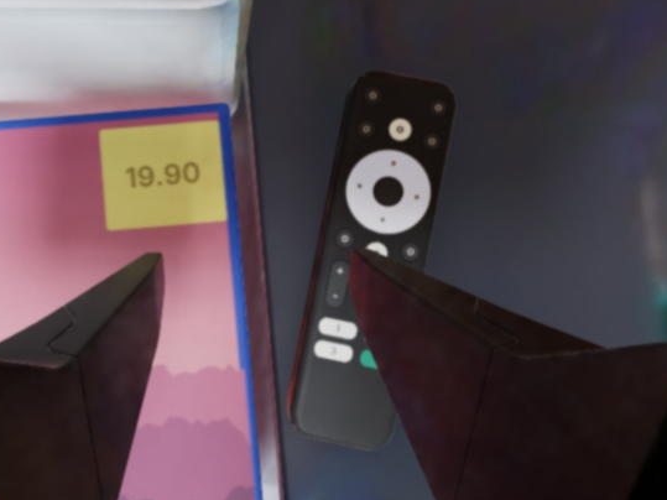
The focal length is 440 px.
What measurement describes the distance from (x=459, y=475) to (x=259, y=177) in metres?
0.116

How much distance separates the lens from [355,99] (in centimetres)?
15.5

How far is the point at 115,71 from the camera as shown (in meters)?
0.110

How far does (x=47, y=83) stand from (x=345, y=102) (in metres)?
0.104

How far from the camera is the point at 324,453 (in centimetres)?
17.9

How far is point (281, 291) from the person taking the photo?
17.0 cm

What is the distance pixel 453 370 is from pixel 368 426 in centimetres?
9.7

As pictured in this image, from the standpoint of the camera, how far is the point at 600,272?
0.197 metres

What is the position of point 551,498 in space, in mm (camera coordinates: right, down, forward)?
(24, 29, 64)

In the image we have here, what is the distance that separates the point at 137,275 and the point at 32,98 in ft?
0.328

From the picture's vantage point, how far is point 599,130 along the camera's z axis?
0.630 feet

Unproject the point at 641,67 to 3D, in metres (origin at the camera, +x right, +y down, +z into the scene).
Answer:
(0.110, -0.071, 0.194)

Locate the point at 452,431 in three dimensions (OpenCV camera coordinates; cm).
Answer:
(1.7, 2.8, 8.1)

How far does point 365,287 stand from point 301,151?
8.0 cm

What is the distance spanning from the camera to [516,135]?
18.5cm

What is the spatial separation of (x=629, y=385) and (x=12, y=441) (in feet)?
0.202

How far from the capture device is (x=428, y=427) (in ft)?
0.287

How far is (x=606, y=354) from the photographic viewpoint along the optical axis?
0.054 meters
